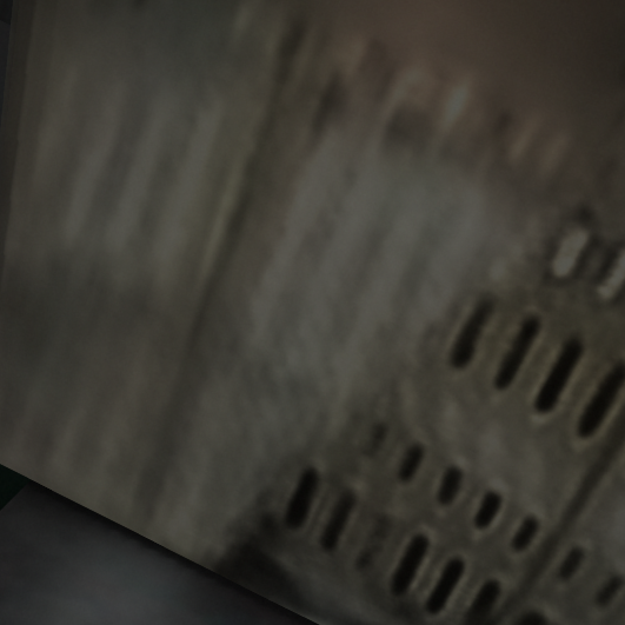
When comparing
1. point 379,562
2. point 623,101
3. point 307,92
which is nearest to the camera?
point 623,101

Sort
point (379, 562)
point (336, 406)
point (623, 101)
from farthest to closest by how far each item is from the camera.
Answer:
point (379, 562), point (336, 406), point (623, 101)

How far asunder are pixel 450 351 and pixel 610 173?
2.65 inches

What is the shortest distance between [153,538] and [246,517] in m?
0.042

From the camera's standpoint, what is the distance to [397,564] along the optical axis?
0.293m

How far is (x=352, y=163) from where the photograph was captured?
0.767ft

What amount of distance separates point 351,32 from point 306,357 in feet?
0.320

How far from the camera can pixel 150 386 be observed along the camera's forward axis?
290 millimetres

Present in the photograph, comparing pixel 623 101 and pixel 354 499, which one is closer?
pixel 623 101

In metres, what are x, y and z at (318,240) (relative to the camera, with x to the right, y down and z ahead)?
(0.002, -0.020, 0.247)

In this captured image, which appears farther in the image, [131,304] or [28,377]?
[28,377]

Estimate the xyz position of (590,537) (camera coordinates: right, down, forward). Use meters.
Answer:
(0.085, 0.068, 0.265)

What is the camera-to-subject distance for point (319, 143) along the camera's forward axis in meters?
0.234

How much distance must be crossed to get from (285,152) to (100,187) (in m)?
0.061

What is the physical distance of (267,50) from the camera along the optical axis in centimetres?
22.7

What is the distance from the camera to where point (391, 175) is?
232mm

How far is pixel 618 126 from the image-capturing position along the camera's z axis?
20.9cm

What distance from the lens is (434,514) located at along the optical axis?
279mm

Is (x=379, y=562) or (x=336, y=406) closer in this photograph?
(x=336, y=406)

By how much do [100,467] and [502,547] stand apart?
14.3 cm

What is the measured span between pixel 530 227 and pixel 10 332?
178 mm

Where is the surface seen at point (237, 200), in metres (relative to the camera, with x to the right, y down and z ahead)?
(-0.022, -0.032, 0.249)

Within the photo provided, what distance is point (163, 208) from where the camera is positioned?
25.8 cm
